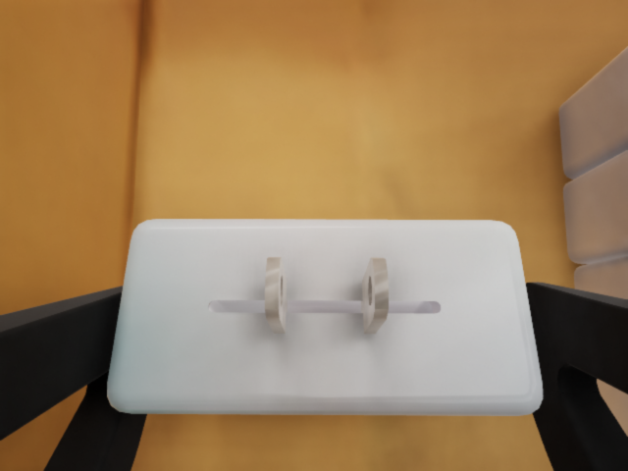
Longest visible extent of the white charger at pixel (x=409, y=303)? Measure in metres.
0.052 m.

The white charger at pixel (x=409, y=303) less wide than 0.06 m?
Yes.

